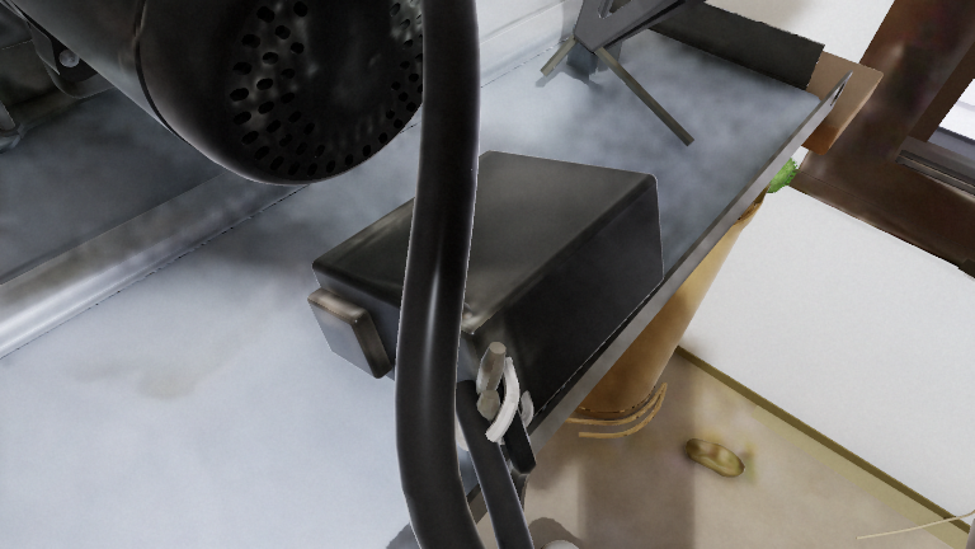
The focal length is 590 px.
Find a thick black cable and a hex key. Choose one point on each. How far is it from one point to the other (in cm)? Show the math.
Thick black cable: pixel (453, 197), depth ≈ 6.8 cm
Hex key: pixel (672, 123), depth ≈ 29.3 cm
Offset in the image plane ≈ 11.6 cm
Depth offset = 29.3 − 6.8 = 22.5 cm
Total distance = √(offset in the image plane² + depth offset²) = √(11.6² + 22.5²) = 25.3 cm
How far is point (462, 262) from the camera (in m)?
0.069
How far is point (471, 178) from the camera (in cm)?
7.0
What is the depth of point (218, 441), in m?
0.183
